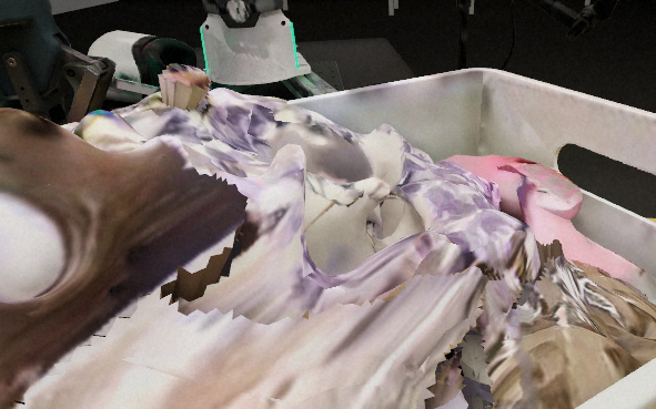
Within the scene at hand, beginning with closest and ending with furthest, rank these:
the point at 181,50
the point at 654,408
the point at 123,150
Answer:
the point at 654,408
the point at 123,150
the point at 181,50

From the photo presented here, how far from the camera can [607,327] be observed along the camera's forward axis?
0.21m

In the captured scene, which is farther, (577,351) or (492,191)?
(492,191)

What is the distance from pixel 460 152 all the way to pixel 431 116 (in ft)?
0.15

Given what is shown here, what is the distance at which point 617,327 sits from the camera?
0.21m

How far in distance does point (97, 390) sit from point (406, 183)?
179mm

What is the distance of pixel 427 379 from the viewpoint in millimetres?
199

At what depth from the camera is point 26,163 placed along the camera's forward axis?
0.15 metres

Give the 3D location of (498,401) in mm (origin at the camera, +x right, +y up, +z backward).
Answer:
(60, -70, -170)

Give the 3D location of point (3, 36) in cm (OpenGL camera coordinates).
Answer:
(-21.6, 11.4, -39.2)

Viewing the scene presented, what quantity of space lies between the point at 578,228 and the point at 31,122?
0.33m

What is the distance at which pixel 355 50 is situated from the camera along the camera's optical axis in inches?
54.55

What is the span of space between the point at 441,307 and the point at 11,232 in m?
0.14

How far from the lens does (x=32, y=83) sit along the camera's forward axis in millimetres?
403

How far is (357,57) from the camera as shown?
1304 mm

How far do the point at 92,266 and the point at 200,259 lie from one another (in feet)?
0.11

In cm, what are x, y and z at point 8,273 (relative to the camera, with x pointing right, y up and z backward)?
(-7.3, -1.6, -13.2)

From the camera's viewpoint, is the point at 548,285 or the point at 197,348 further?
the point at 548,285

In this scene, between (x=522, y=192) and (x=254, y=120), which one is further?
(x=254, y=120)

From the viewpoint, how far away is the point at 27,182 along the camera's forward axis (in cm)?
14.3

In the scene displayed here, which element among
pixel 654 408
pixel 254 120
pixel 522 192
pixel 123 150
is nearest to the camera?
pixel 654 408

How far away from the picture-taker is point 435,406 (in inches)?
7.93

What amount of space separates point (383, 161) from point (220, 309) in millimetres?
226
